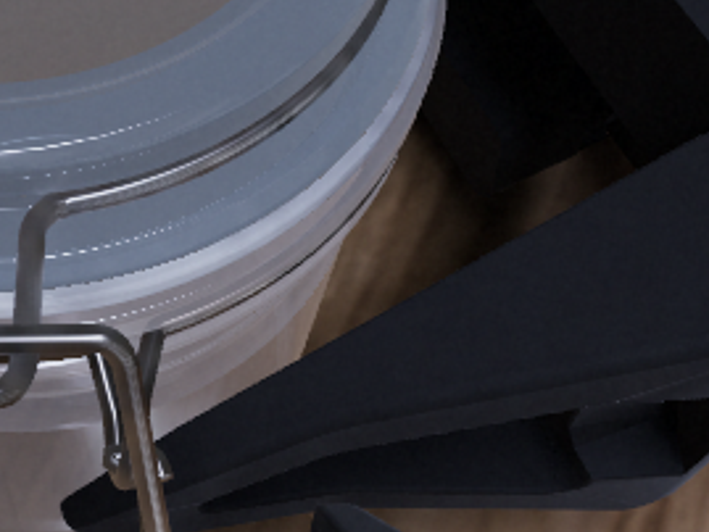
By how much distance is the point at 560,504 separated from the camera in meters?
0.148

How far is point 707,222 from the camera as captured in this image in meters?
0.101

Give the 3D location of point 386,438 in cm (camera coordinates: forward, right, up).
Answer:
(11.3, 0.3, -1.8)

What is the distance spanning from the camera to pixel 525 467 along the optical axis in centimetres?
14.2

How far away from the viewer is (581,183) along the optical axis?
7.70 inches

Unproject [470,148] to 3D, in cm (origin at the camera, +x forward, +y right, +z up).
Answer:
(17.3, 1.6, 1.7)

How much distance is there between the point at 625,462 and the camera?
13.7cm

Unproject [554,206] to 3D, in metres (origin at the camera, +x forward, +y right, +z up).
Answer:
(0.192, 0.032, 0.009)

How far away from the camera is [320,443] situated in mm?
111

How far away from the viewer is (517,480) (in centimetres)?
14.1

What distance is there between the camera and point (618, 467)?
137 millimetres

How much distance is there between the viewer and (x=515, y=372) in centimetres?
10.3

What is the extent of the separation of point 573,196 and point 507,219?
1.3 centimetres

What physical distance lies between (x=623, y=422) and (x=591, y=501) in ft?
0.052
